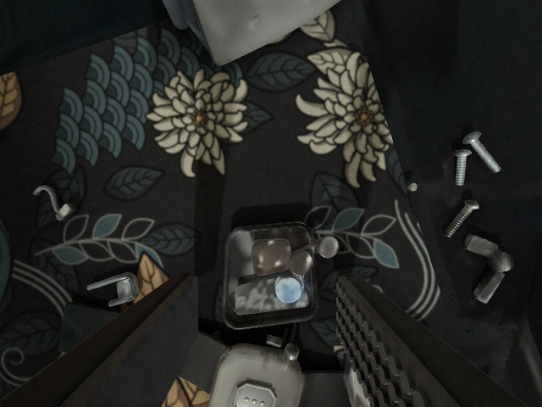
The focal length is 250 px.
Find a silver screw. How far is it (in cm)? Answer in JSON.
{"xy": [468, 205], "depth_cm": 9.7}
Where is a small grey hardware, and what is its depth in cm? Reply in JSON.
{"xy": [482, 245], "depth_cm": 9.7}
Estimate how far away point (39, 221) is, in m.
0.098
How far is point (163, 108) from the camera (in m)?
0.096
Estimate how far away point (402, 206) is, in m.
0.098
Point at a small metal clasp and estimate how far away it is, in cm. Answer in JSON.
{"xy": [124, 287], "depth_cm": 9.6}
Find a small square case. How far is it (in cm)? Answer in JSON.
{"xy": [262, 292], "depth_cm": 9.3}
